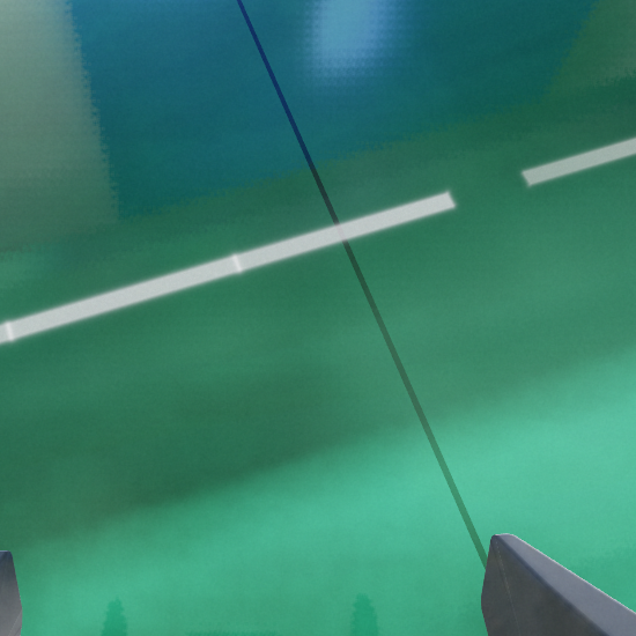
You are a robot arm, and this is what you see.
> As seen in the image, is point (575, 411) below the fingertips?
No.
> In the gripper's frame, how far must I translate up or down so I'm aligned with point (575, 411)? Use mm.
13 mm down.
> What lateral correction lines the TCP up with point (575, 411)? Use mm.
81 mm to the right.
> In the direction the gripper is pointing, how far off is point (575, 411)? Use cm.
6.8 cm.
